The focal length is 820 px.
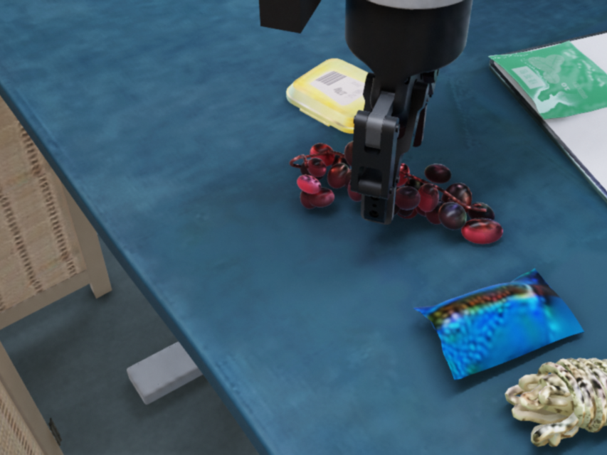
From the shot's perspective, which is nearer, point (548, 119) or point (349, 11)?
point (349, 11)

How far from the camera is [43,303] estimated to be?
4.836ft

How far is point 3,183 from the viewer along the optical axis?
126.5cm

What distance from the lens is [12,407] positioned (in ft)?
3.059

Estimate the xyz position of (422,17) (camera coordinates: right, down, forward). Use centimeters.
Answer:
(6.6, -11.7, 45.2)

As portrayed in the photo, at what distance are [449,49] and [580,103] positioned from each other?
0.836 ft

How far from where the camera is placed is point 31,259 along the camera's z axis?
139.6 cm

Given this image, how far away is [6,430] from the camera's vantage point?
90.6cm

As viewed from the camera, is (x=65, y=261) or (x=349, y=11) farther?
(x=65, y=261)

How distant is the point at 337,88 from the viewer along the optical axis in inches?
27.52

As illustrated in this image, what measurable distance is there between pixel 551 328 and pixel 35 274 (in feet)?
3.608

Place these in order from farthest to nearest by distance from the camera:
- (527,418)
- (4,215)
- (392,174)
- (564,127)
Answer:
(4,215) → (564,127) → (392,174) → (527,418)

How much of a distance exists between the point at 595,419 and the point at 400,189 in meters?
0.200

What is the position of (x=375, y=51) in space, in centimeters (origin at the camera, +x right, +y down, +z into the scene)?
(4.2, -10.3, 47.6)

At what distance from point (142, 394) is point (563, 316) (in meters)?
0.976

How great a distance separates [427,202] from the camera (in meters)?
0.574

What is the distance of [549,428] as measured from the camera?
0.452 m
